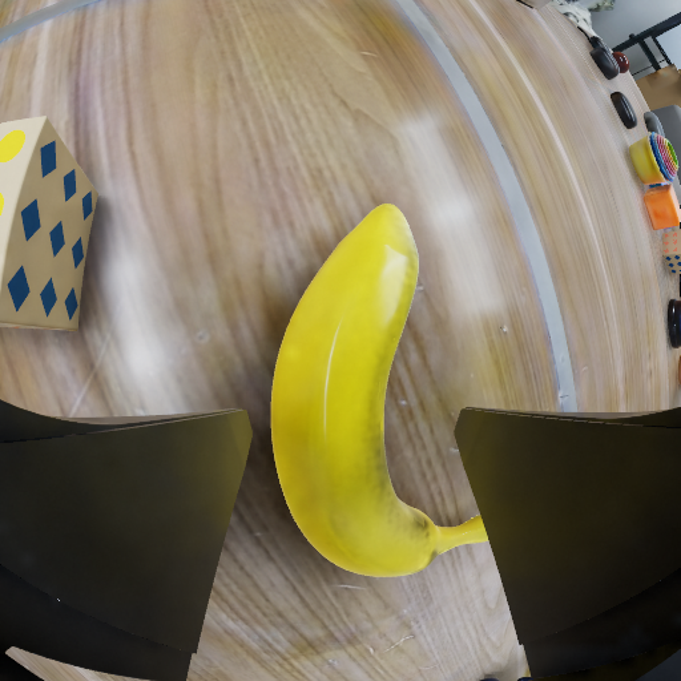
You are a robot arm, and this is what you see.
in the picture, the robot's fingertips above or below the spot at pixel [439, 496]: above
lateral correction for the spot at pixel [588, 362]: right
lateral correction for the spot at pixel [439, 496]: right
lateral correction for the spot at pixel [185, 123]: left
